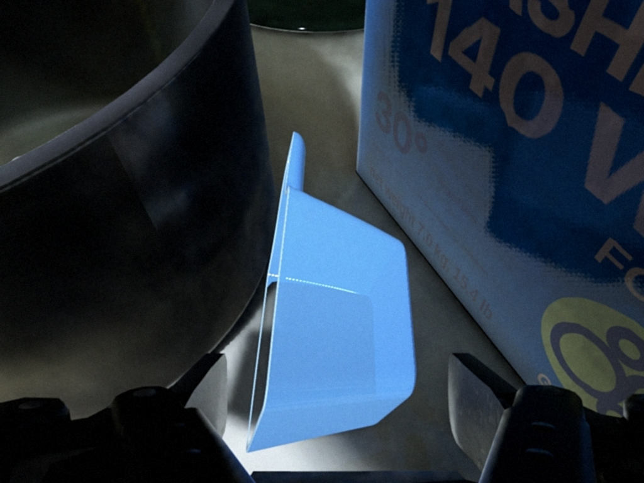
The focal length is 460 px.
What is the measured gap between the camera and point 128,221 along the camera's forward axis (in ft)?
0.345

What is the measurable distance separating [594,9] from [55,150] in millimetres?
105

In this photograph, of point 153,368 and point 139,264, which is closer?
point 139,264

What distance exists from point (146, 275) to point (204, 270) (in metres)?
0.023

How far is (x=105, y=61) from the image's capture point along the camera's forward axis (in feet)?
0.791

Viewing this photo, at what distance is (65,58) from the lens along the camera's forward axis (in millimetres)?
238

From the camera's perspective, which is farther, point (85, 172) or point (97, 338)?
point (97, 338)

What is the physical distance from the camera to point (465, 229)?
6.57 inches

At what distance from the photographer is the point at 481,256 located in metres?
0.164

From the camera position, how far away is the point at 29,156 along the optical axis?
81mm

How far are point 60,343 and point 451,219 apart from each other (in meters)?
0.132

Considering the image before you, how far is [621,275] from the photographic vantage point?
0.363 ft

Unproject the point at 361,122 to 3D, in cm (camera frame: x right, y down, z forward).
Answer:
(1.8, -5.5, 21.1)

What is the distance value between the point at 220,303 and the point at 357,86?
18.0 centimetres

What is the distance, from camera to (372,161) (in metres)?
0.217

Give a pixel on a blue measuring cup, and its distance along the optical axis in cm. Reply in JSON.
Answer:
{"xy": [316, 368], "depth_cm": 12.4}

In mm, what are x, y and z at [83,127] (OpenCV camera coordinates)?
(-44, -21, 85)

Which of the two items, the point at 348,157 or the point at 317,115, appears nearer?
the point at 348,157
